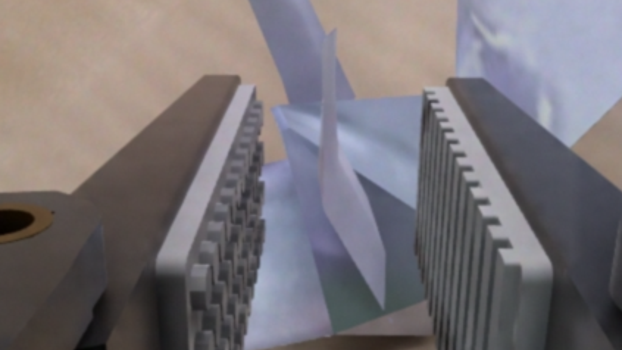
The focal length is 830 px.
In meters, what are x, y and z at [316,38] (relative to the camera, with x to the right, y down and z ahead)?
(0.001, -0.023, 0.143)

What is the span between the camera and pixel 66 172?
0.203 m

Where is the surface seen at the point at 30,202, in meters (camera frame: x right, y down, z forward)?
(-0.016, 0.002, 0.048)

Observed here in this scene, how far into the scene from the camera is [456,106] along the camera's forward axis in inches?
3.69

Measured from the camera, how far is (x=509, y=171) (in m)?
0.069

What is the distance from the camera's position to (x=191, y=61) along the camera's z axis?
0.671ft

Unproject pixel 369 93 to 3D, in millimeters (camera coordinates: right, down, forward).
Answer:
(13, -18, 188)

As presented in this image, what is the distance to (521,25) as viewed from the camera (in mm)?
122

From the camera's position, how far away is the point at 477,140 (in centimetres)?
8.1

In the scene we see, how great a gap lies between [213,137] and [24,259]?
0.136ft

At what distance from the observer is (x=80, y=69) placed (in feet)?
0.699

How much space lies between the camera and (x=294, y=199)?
15.4 centimetres

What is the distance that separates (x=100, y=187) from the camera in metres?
0.064

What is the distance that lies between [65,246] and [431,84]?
5.90 inches
